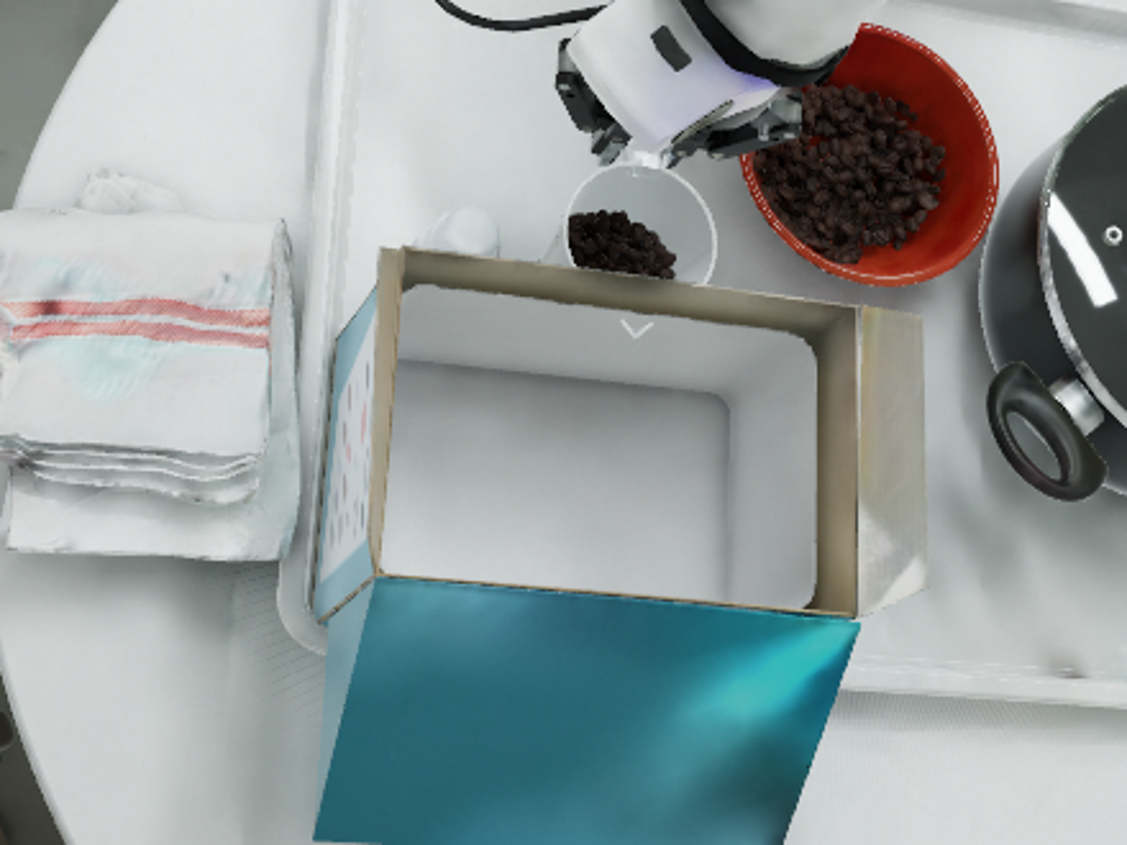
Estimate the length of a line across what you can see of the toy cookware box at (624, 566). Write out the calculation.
Real size ≈ 29.3 cm
Edge pixels: (317, 539), (916, 593)
Size in pixels = √((916 - 317)² + (593 - 539)²) = 601 px
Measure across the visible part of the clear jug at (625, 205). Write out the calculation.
Real size ≈ 7.5 cm
Edge pixels: (571, 198), (712, 217)
Size in pixels = √((712 - 571)² + (217 - 198)²) = 142 px
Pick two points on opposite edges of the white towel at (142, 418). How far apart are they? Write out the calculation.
Real size ≈ 17.7 cm
Edge pixels: (139, 555), (149, 212)
Size in pixels = √((149 - 139)² + (555 - 212)²) = 343 px
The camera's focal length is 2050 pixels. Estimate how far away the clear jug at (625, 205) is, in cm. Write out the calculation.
Distance = focal length × real size / size in pixels = 2050 × 7.5 / 142 = 108.3 cm
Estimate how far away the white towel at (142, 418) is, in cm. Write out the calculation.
Distance = focal length × real size / size in pixels = 2050 × 17.7 / 343 = 105.8 cm
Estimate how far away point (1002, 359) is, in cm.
118.6
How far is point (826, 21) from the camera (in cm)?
85.6
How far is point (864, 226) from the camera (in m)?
1.22
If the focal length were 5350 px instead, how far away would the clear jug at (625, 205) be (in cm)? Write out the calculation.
Distance = focal length × real size / size in pixels = 5350 × 7.5 / 142 = 282.6 cm
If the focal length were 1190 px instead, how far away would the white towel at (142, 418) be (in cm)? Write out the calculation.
Distance = focal length × real size / size in pixels = 1190 × 17.7 / 343 = 61.4 cm
